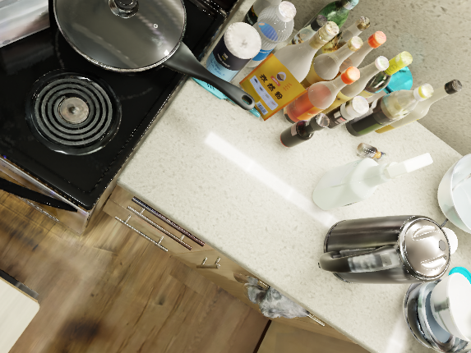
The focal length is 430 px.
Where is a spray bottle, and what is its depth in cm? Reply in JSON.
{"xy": [350, 185], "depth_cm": 90.3}
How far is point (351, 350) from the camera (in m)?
1.217
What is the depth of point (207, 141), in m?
0.993
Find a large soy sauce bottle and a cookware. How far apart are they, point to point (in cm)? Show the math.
Large soy sauce bottle: at (386, 107), depth ≈ 97.4 cm
Cookware: at (123, 6), depth ≈ 82.0 cm
Difference across the image ≈ 59.7 cm
Depth difference = 97.4 - 82.0 = 15.4 cm
Straight-line distance = sqrt(difference across the image^2 + depth difference^2) = sqrt(59.7^2 + 15.4^2) = 61.7 cm
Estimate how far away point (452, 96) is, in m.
1.060
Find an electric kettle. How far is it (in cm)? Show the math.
Position in the image: (413, 249)
Opposite edges: (327, 249), (455, 249)
Apparent size = 455 - 327 = 128 px
Physical size ≈ 26.0 cm
Depth = focal length * physical size / apparent size = 430 * 26.0 / 128 = 87.3 cm
